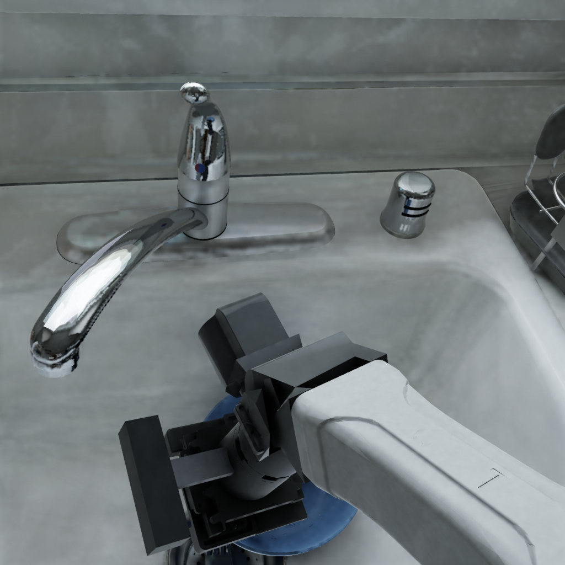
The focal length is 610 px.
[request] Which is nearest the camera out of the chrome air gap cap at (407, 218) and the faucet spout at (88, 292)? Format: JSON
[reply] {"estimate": "faucet spout"}
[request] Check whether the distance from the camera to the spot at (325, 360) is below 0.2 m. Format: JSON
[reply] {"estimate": false}
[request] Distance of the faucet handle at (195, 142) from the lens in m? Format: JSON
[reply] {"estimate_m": 0.482}
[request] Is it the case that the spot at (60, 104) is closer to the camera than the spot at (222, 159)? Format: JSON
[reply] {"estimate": false}
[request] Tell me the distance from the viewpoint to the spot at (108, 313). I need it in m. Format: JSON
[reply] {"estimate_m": 0.550}
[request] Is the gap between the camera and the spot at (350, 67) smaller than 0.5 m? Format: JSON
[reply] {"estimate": false}
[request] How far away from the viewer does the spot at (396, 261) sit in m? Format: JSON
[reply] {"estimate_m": 0.591}
